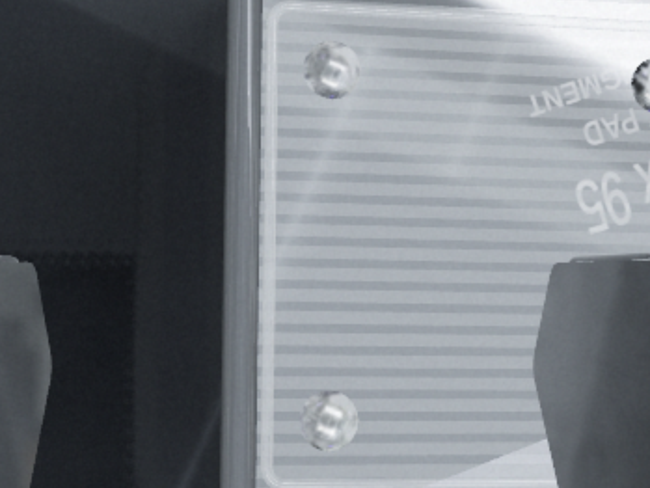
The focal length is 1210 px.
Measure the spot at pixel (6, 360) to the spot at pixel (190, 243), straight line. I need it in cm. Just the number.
9.6

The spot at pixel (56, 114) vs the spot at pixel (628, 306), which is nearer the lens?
spot at pixel (628, 306)

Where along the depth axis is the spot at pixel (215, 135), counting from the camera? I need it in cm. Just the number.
17.8

